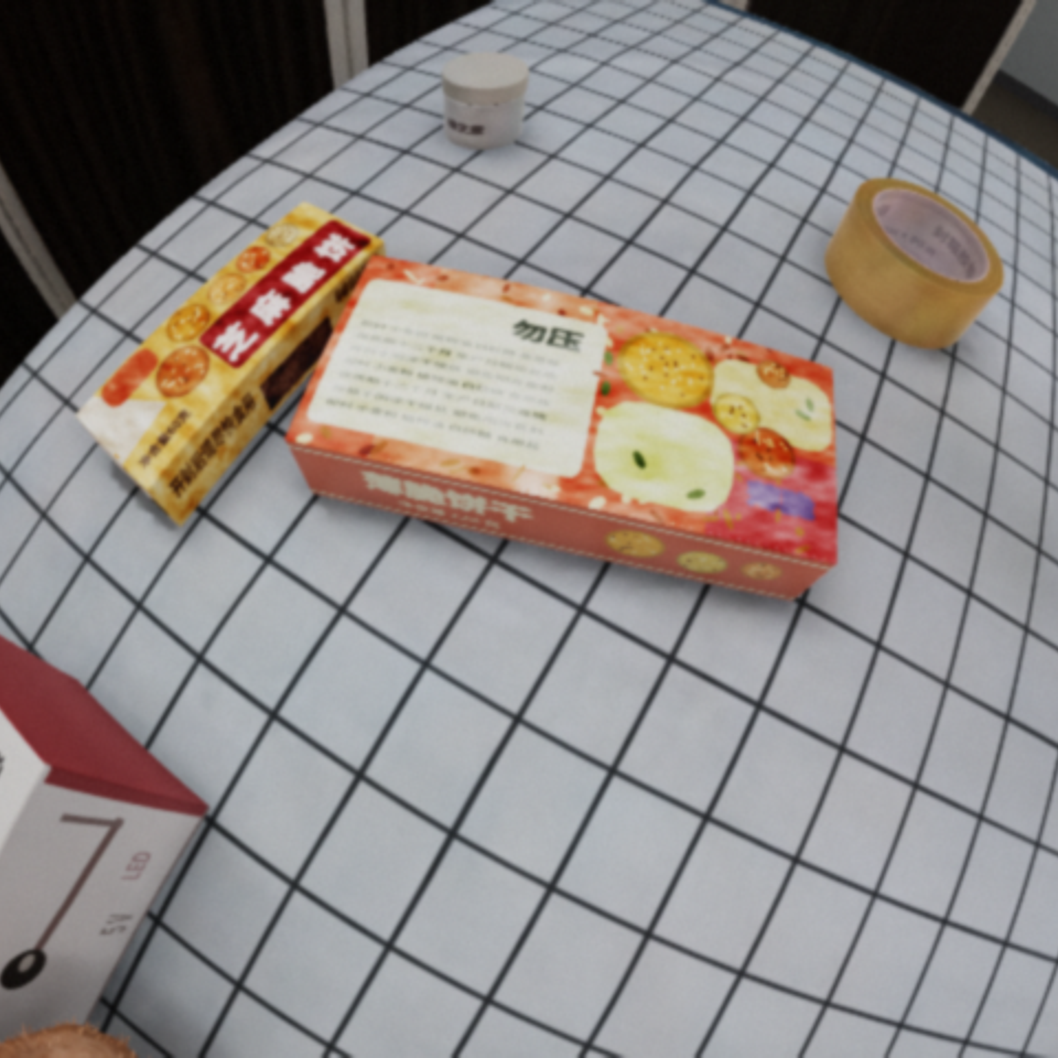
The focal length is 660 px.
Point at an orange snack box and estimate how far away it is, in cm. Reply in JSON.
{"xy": [635, 448], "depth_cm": 23.2}
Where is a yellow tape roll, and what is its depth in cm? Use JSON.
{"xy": [889, 243], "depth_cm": 30.5}
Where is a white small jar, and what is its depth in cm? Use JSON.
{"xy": [494, 126], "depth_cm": 34.2}
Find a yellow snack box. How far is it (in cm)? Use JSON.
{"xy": [186, 395], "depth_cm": 22.1}
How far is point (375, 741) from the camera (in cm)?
21.6
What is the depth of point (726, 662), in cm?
24.9
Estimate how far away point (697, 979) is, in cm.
19.7
